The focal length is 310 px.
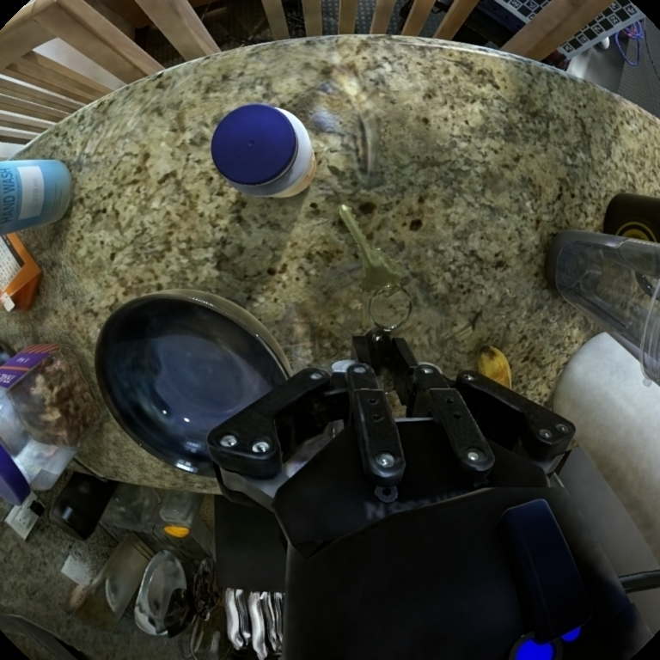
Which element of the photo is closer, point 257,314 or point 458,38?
point 257,314

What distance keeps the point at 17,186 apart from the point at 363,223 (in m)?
0.294

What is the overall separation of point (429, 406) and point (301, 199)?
183 mm

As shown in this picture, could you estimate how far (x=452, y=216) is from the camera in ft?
0.743

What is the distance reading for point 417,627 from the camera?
2.4cm

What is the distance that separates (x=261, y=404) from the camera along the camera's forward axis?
103mm

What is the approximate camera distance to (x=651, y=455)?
0.473ft

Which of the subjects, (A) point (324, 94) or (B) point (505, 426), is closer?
(B) point (505, 426)

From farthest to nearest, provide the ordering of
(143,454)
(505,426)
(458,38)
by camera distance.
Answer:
(458,38) → (143,454) → (505,426)

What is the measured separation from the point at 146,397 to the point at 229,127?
0.264m

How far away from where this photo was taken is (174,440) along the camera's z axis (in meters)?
0.273

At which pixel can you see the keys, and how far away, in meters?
[372,282], 0.160 meters

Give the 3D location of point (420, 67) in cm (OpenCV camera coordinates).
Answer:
(7.2, -20.9, 17.4)

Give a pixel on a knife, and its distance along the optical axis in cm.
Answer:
(232, 633), 28.3 cm

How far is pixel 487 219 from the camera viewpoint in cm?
22.6

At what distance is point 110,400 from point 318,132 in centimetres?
29.1

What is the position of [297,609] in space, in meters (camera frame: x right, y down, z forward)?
(-0.006, 0.050, 0.039)

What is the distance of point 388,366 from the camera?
176 mm

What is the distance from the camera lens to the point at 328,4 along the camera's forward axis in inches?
29.16
